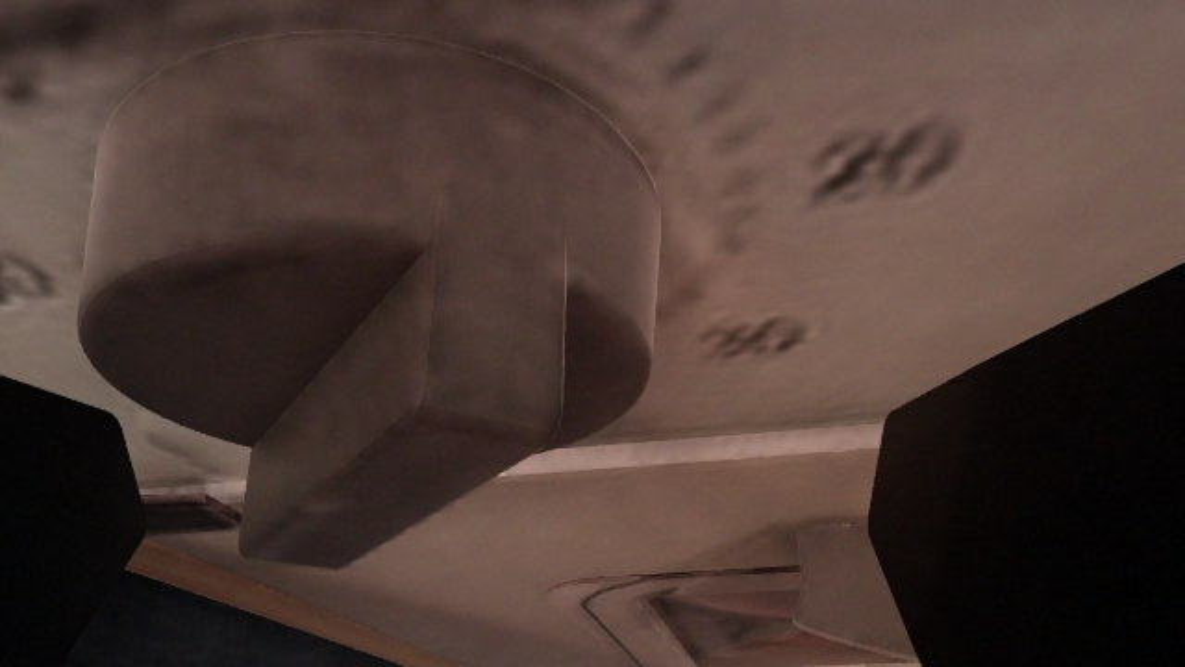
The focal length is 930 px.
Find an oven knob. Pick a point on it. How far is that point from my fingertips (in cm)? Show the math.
Where the fingertips would meet: pixel (504, 467), depth ≈ 7.5 cm
Oven knob: pixel (487, 213), depth ≈ 5.2 cm
Ahead = object depth − fingertip depth = 5.2 − 7.5 = -2.3 cm
Right of the fingertips ≈ 0.1 cm
Down from the fingertips ≈ -1.7 cm
Total distance = √(ahead² + right² + down²) = √((-2.3)² + 0.1² + (-1.7)²) = 2.9 cm
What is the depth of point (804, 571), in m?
0.140
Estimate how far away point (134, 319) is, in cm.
5.7
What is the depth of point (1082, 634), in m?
0.045
